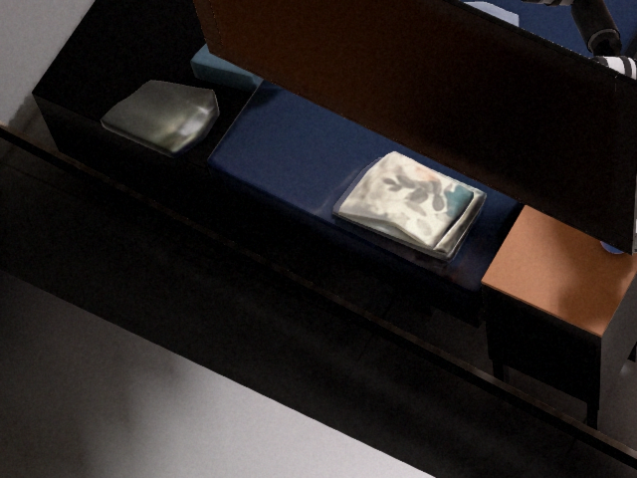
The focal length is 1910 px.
I need the width of the folded cream cloth at pixel 415,211. (Unit: metres) Number only.
=> 0.17
Report the longest visible dimension of the folded cream cloth at pixel 415,211. (Unit: metres) Number only.
=> 0.24
What's the distance from my viewpoint to the folded cream cloth at pixel 415,211? (Unit: metres) Number only.
=> 4.40
